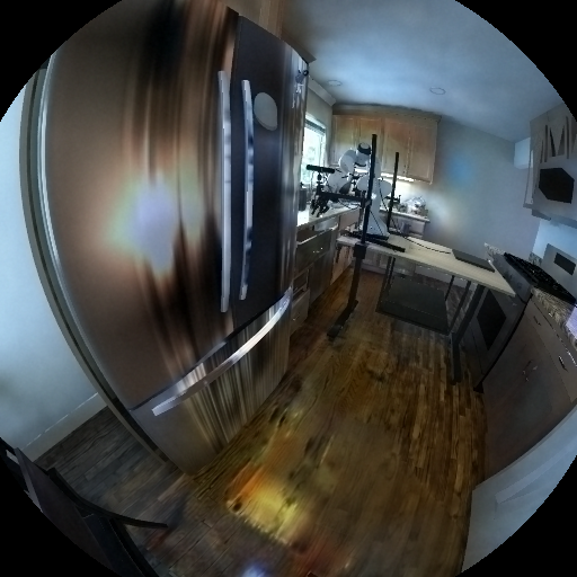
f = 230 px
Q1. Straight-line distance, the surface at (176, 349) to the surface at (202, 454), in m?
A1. ~0.601 m

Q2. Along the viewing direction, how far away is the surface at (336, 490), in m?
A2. ~0.777 m

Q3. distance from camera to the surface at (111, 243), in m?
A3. ~0.329 m

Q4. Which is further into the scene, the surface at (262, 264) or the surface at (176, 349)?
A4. the surface at (262, 264)

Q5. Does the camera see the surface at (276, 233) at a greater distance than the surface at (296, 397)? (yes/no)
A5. no

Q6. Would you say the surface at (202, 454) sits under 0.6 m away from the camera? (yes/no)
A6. no

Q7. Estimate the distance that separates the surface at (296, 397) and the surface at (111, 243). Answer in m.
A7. ~1.290 m

